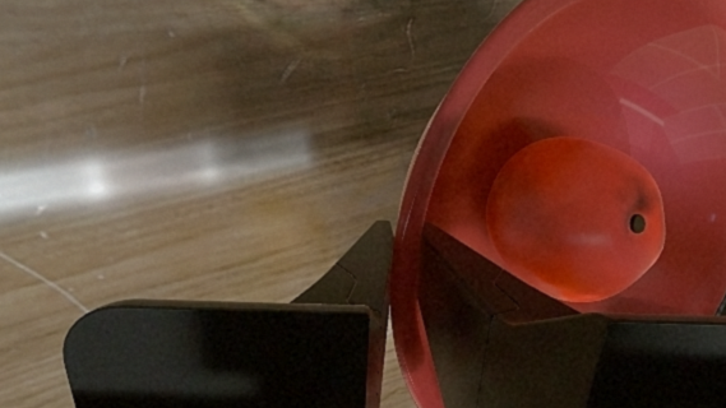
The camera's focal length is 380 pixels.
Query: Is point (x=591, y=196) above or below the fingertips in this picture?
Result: above
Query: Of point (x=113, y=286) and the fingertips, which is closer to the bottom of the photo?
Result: point (x=113, y=286)
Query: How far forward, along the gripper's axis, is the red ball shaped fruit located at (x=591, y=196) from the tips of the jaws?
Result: 0.9 centimeters
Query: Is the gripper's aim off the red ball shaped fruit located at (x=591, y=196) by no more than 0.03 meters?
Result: nope
